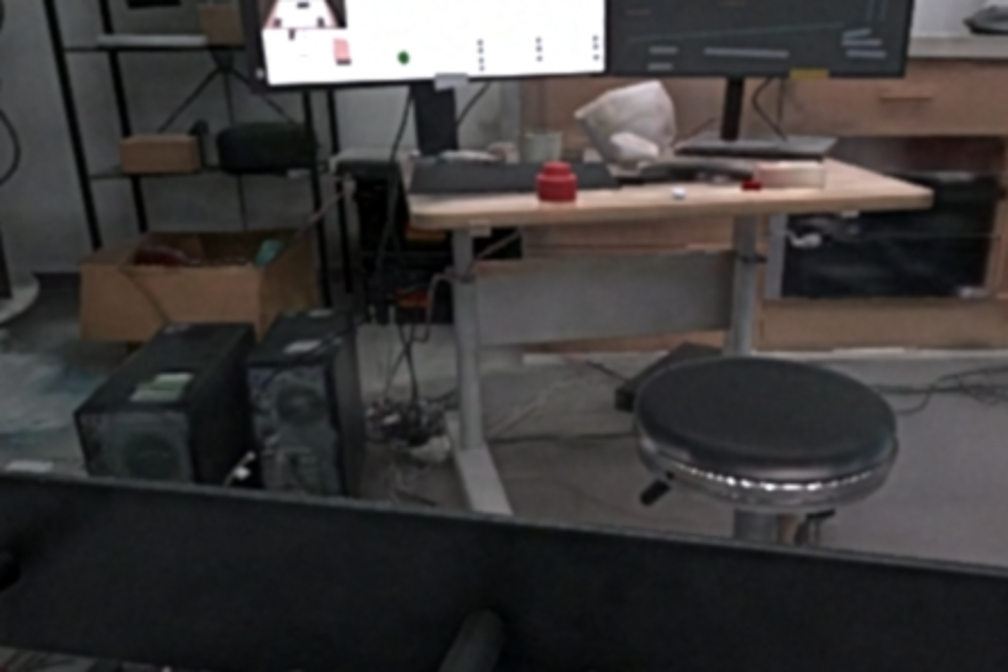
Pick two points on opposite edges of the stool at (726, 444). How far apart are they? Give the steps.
Actual size ≈ 30.3 cm
Edge pixels: (633, 434), (894, 462)
Size in pixels = √((894 - 633)² + (462 - 434)²) = 262 px
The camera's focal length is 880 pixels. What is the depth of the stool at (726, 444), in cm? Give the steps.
Depth = focal length · actual size / size in pixels = 880 · 30.3 / 262 = 101.8 cm
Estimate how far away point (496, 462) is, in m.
1.89
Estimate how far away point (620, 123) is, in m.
1.61
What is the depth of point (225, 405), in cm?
148.9
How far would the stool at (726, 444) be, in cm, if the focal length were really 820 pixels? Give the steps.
Depth = focal length · actual size / size in pixels = 820 · 30.3 / 262 = 94.8 cm
